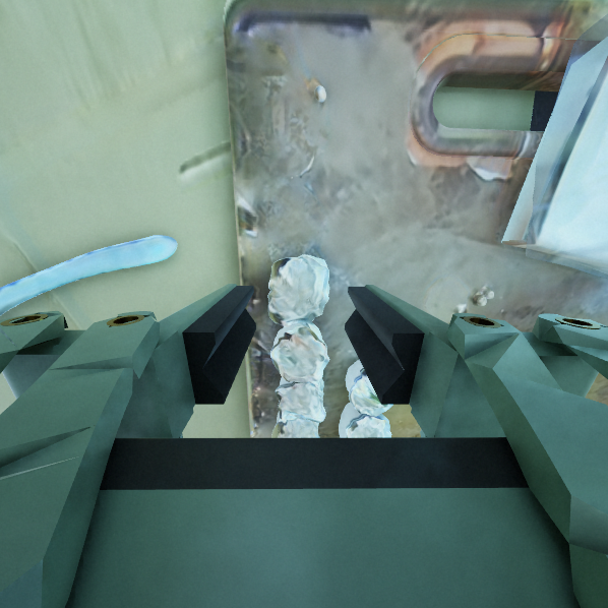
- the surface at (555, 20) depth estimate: 108 mm.
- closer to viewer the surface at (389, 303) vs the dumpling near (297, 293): The surface at (389, 303).
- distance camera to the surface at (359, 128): 116 mm.
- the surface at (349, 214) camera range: 127 mm.
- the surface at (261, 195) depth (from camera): 122 mm.
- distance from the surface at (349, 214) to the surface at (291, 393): 113 mm.
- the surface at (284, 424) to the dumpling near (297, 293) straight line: 89 mm.
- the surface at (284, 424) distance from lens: 141 mm.
